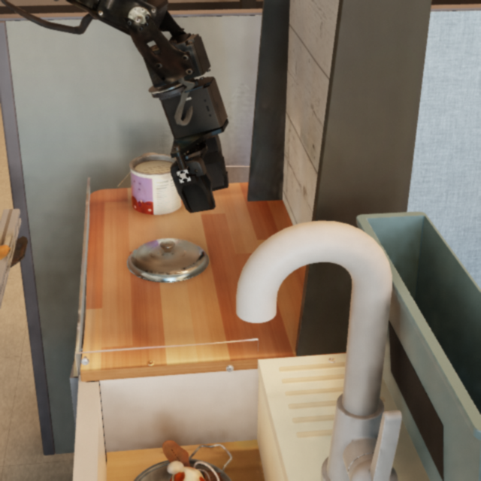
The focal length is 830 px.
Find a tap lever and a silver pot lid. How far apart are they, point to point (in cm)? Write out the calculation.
Tap lever: at (381, 465), depth ≈ 54.9 cm
Silver pot lid: at (174, 257), depth ≈ 90.9 cm
Gap in the image plane ≈ 20.9 cm
Depth gap = 90.9 - 54.9 = 36.0 cm
Distance = sqrt(gap in the image plane^2 + depth gap^2) = sqrt(20.9^2 + 36.0^2) = 41.6 cm
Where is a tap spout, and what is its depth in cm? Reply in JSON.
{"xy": [328, 239], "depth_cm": 52.0}
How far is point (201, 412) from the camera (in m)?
0.793
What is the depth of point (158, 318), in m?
0.829
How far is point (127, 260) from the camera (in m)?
0.927
